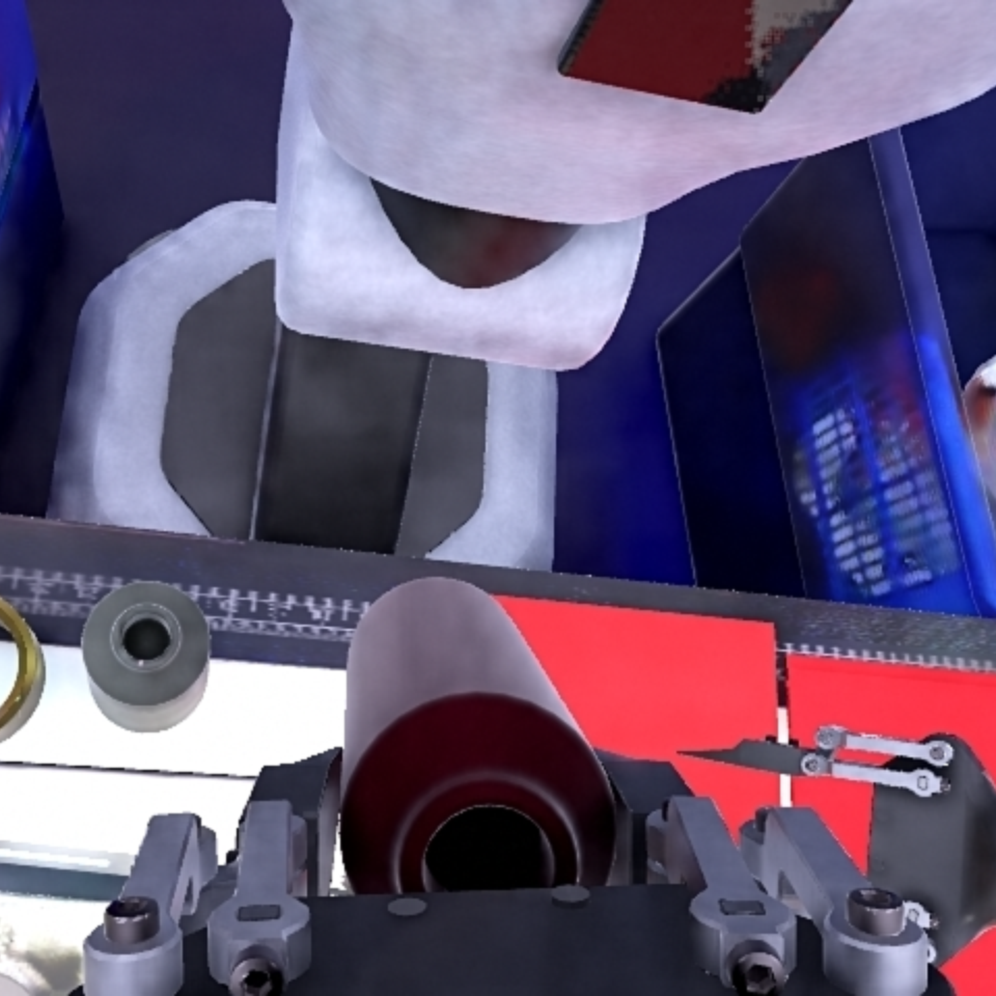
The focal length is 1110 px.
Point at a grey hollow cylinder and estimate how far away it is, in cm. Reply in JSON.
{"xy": [164, 677], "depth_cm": 46.1}
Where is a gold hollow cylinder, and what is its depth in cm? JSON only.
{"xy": [9, 718], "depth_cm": 52.6}
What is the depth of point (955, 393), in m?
0.914
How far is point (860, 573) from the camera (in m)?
1.056
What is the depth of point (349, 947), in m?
0.125
